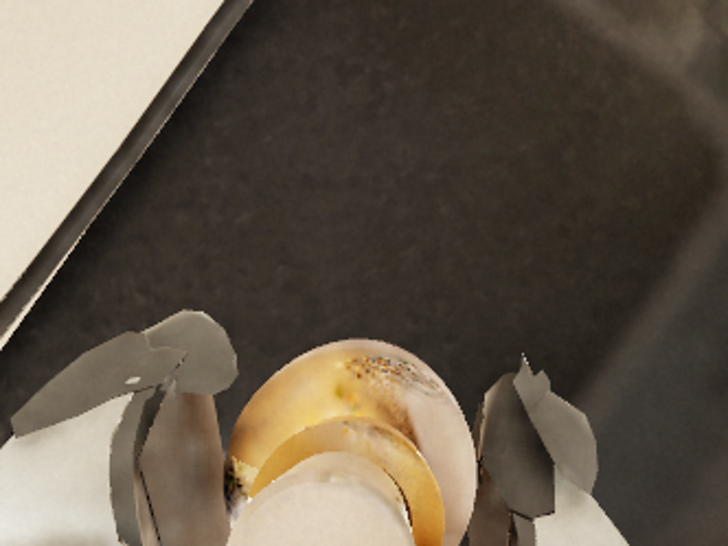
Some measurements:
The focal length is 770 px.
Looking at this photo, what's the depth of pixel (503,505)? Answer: around 4.0 inches
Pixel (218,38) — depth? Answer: around 7.4 inches
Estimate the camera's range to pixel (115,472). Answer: around 3.3 inches
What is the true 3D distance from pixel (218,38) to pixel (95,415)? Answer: around 4.8 inches
